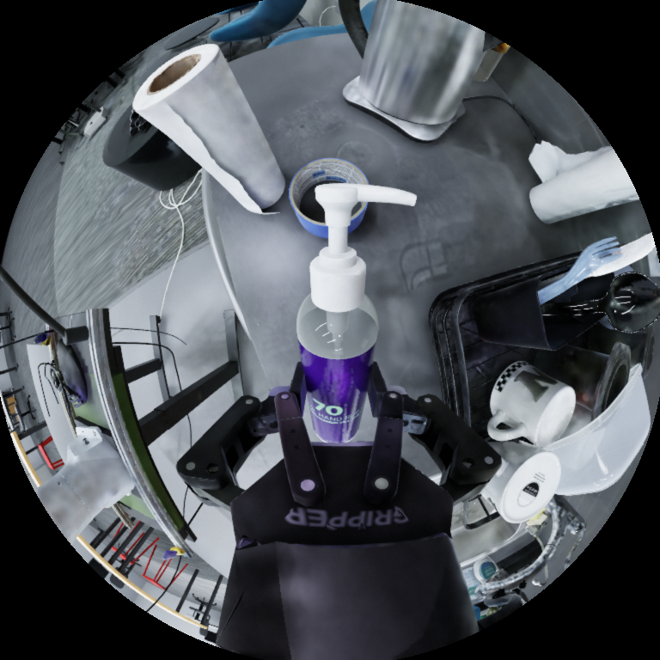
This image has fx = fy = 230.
The estimated depth of the white paper roll at (207, 134) from the camera is 0.103 metres.
From the lens, the white mug at (523, 386) is about 0.187 metres away.
Of the purple bottle at (340, 342) and the paper towel roll at (551, 195), the one with the larger depth is the paper towel roll.
Going straight from the white paper roll at (207, 134) to the spot at pixel (511, 384) covers 0.367 metres.
